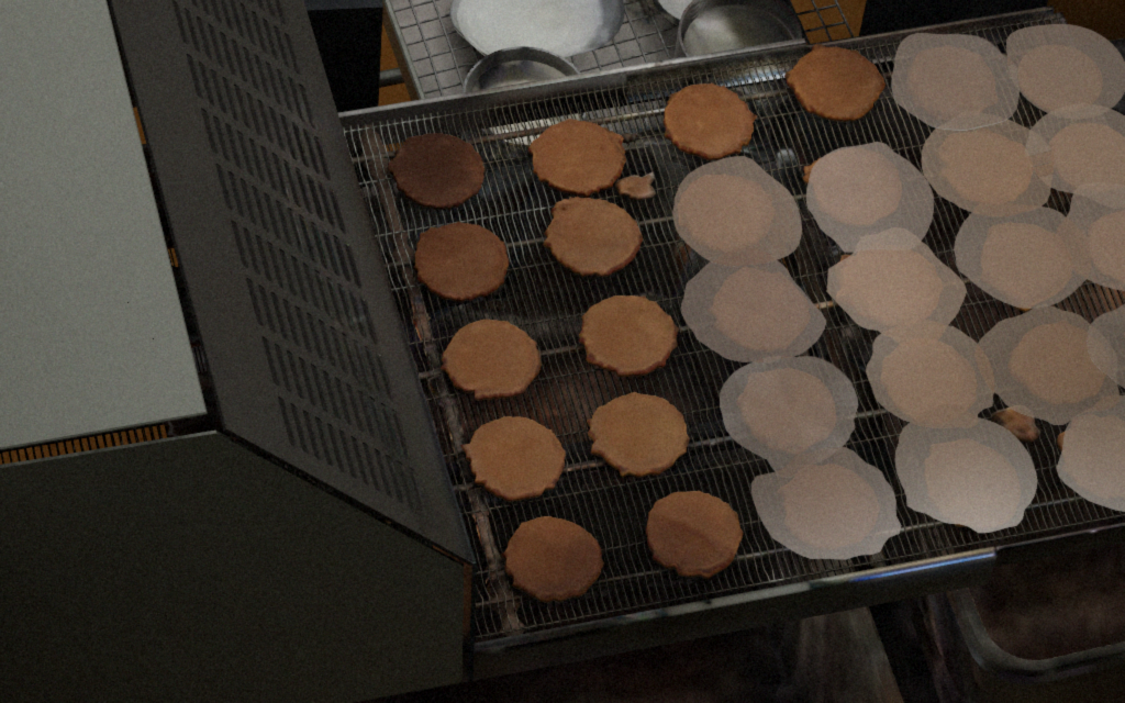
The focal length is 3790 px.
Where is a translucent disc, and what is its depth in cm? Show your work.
Location: (956, 73)
Endpoints: (891, 80), (1018, 84)
Size in the image = sqrt((1018 - 891)**2 + (84 - 80)**2) = 127 px
Physical size ~ 13.0 cm
Distance = focal length * physical size / size in the image = 3790 * 13.0 / 127 = 388.0 cm
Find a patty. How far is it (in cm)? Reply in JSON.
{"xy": [835, 97], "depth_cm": 380.3}
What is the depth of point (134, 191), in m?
3.08
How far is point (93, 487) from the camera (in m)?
3.00
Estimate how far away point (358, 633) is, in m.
3.28
